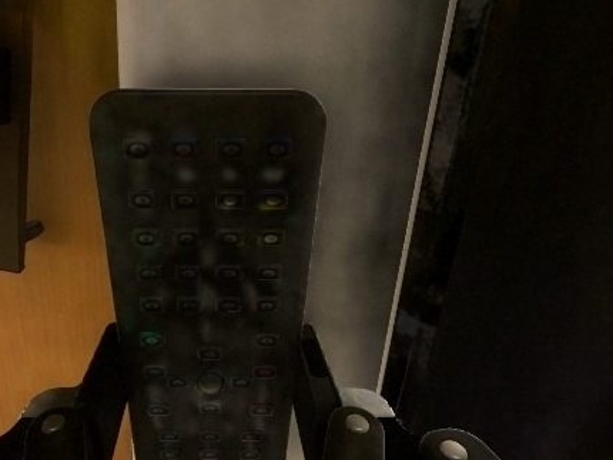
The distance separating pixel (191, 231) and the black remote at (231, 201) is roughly 1.3 cm.
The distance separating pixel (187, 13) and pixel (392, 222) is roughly 8.7 cm.
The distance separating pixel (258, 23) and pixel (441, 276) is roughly 7.9 cm.
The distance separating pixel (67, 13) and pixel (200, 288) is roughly 69.4 cm.
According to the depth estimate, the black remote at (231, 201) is 9.1 cm from the camera.
